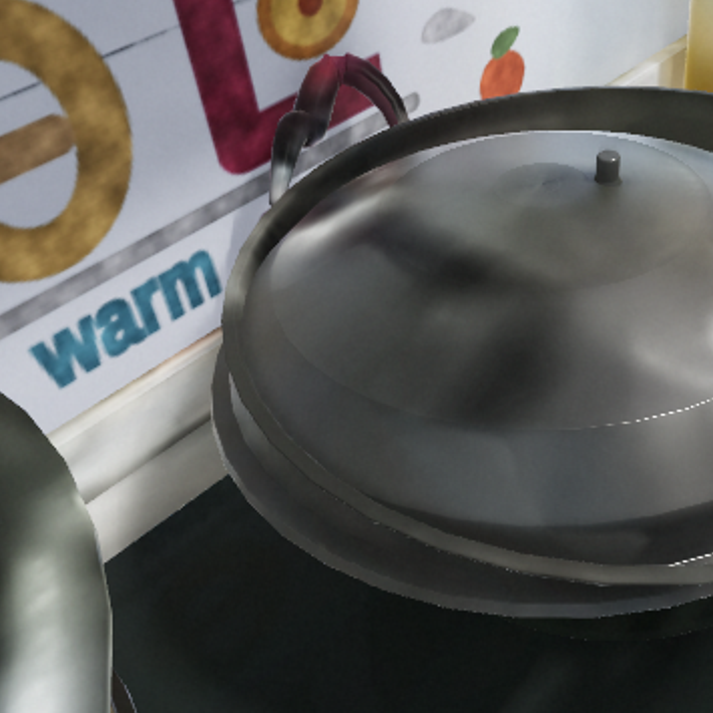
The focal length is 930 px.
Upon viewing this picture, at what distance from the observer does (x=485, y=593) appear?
319 mm

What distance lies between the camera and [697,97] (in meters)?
0.52

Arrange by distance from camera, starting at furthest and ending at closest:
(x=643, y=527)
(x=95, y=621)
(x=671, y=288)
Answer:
(x=671, y=288) > (x=643, y=527) > (x=95, y=621)

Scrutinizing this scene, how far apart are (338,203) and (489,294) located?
12.7 centimetres

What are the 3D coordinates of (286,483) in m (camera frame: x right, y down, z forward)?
(-0.027, 0.049, 0.368)

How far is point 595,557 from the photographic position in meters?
0.31

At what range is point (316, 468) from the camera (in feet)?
1.12

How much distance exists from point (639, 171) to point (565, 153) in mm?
37

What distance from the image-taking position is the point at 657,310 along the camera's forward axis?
331 mm

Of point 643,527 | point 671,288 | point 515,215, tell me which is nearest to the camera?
point 643,527

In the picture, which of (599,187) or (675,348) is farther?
(599,187)

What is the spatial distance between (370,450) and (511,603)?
0.237ft

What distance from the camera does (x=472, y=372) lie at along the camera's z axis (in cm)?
33.0

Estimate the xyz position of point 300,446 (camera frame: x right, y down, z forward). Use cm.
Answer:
(-2.0, 3.4, 35.4)

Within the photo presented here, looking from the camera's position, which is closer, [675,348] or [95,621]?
[95,621]

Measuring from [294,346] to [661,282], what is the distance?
0.14 meters

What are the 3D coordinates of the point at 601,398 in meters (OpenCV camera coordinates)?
(0.085, 0.015, 0.315)

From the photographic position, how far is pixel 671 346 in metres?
0.32

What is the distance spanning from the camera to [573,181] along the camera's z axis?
38.7cm

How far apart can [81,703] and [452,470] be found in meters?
0.16

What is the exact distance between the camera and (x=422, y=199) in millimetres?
402

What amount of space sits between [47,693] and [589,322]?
21.4 cm
